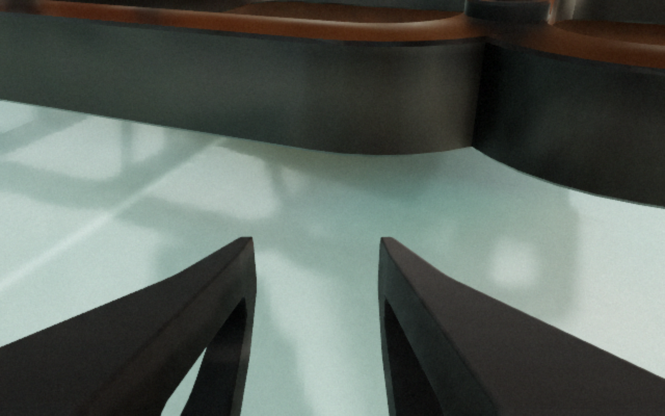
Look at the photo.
What distance is point (240,239) from the camera at?

11.3 cm

From this vantage point, how far off is point (447,122)?

10.1 cm

What's the camera depth reading for point (14,85)?

12.9 cm

Tell me how far it is between point (156,34) and point (240,239).

4.5 cm

